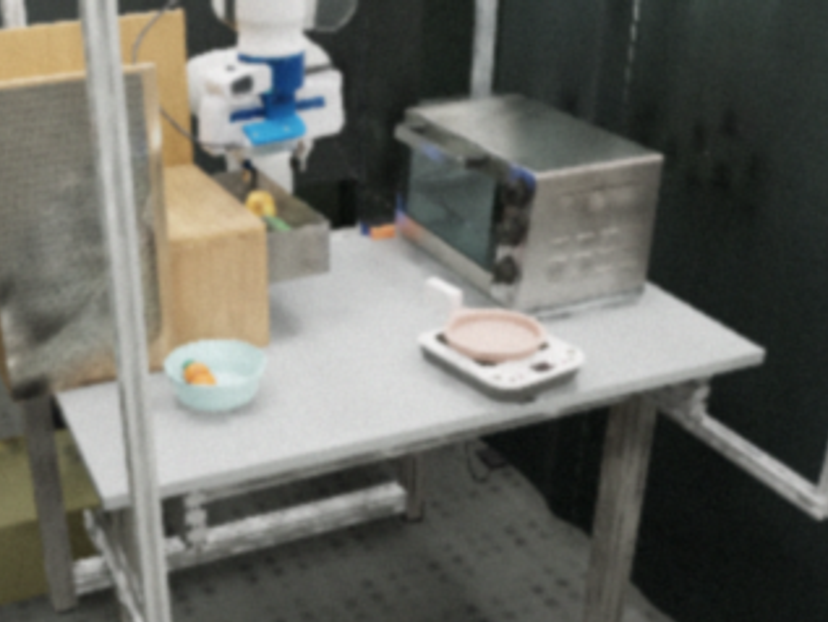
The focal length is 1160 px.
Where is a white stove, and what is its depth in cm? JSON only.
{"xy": [500, 385], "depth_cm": 141.9}
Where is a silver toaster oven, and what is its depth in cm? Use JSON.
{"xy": [534, 202], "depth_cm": 155.0}
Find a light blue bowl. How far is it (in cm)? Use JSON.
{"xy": [228, 367], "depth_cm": 151.7}
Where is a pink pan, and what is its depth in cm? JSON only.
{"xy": [521, 341], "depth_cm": 151.3}
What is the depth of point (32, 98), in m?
1.319
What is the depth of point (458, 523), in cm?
270.6
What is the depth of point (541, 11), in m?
2.323
